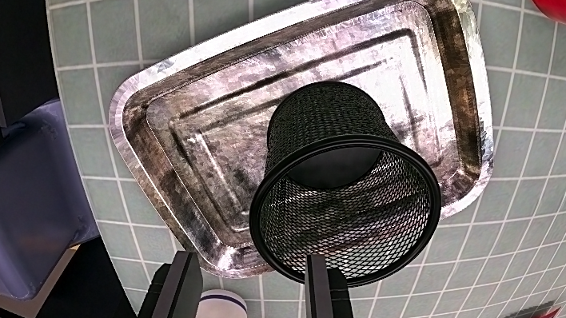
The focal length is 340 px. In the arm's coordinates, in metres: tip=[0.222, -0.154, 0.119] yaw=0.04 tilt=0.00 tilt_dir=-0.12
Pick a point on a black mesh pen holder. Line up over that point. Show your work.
Black mesh pen holder: at (322, 119)
Spot straight below the gripper: (256, 225)
Error right in the picture ≈ 0.030 m
Error up in the picture ≈ 0.037 m
Picture right, in the arm's axes = (cos(yaw), sin(yaw)) = (cos(0.04), sin(0.04)) = (0.999, 0.040)
Picture up, in the arm's axes = (-sin(yaw), cos(yaw)) = (-0.040, 0.999)
Move = error right × picture right + error up × picture up = 0.030 × (0.999, 0.040) + 0.037 × (-0.040, 0.999) = (0.028, 0.038) m
Target = tip + move = (0.222, -0.154) + (0.028, 0.038) = (0.250, -0.116) m
Distance to move = √(0.028² + 0.038²) = 0.047 m
Lined up already (within 0.02 m)? 0.047 ≥ 0.02, so no
